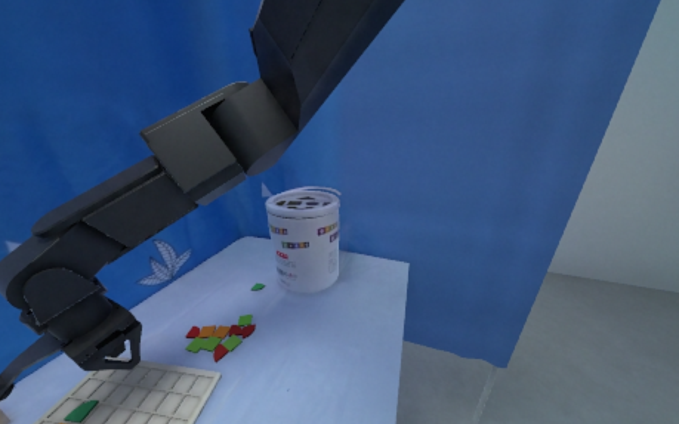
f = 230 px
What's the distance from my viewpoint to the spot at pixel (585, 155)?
508 millimetres

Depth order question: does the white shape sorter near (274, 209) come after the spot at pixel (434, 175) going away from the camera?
nope

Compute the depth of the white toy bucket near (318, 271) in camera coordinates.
538 millimetres

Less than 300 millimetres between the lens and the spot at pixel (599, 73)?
nope

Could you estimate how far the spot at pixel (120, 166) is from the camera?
456 millimetres

